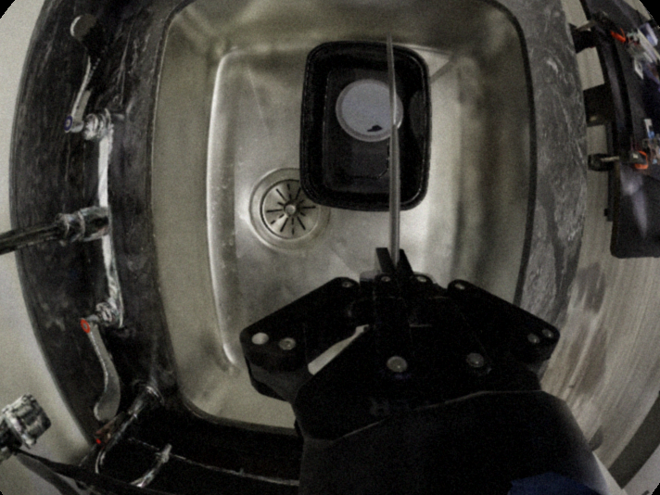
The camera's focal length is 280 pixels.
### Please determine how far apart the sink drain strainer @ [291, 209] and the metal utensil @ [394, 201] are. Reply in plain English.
Around 25.2 cm.

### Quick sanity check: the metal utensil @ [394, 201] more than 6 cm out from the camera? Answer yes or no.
yes

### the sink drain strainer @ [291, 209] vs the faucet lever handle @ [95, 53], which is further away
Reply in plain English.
Looks like the sink drain strainer.

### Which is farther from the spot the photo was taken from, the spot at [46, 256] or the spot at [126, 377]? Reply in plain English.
The spot at [126, 377] is the more distant one.

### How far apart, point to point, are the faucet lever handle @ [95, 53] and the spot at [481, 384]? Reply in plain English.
approx 34.4 cm

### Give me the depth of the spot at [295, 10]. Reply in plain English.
Maybe 25.7 cm.

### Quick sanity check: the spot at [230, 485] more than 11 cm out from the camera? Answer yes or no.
yes

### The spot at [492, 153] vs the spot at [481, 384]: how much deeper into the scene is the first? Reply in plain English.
23.5 cm.

